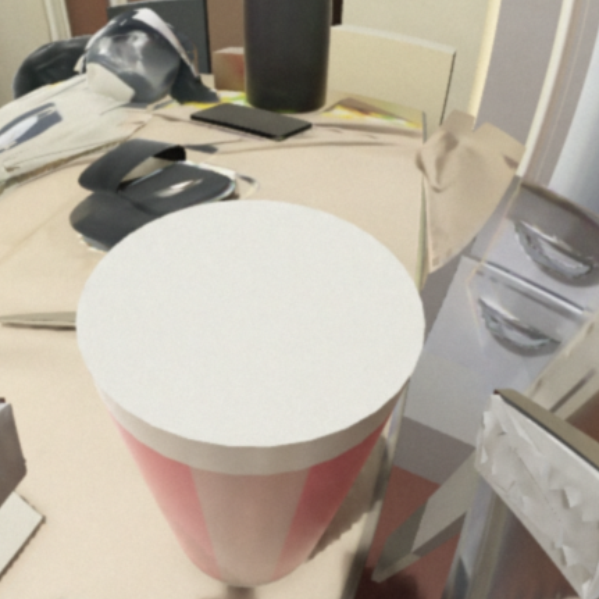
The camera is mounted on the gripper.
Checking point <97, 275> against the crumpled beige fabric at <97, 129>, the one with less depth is point <97, 275>.
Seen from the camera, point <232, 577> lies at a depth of 0.16 metres.
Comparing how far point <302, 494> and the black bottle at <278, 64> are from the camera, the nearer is point <302, 494>.
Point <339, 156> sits 0.55 metres from the camera.
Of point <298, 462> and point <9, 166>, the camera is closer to point <298, 462>.
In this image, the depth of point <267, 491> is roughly 0.08 metres.
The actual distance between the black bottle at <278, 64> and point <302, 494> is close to 0.66 metres.
